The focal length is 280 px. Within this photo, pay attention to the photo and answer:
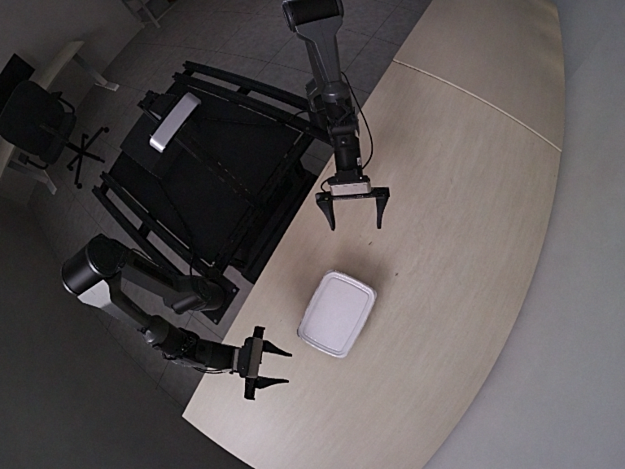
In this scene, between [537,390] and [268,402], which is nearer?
[537,390]

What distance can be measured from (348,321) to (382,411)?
0.934 feet

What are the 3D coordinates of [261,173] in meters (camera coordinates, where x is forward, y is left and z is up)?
(0.802, 0.152, 0.182)

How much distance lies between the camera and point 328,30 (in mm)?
370

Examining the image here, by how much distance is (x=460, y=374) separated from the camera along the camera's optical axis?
59.5 centimetres

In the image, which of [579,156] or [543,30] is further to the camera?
[543,30]

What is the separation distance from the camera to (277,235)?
1.329 meters

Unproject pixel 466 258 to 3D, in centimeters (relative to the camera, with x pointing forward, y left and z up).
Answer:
(65.6, -41.3, -6.4)

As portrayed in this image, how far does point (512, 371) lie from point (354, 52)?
2.123m

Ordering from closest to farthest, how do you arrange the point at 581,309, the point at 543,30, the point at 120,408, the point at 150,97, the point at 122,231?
the point at 150,97
the point at 581,309
the point at 543,30
the point at 120,408
the point at 122,231

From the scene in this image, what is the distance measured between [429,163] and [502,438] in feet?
2.399

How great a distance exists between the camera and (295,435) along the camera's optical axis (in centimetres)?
62.3

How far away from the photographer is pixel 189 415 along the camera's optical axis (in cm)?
67.1

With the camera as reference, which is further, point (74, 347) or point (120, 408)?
point (74, 347)

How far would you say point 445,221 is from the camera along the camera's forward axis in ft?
2.246

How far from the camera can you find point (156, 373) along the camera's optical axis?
146.8cm

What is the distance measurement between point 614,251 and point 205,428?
3.762ft

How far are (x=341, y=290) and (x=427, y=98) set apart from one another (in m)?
0.662

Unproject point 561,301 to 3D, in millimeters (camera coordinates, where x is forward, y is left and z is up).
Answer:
(438, -573, -155)

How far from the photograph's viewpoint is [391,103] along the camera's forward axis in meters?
0.781

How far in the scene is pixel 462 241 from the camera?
0.667 meters

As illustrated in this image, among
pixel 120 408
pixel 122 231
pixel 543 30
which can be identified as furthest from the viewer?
pixel 122 231

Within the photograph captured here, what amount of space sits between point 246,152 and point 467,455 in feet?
3.436
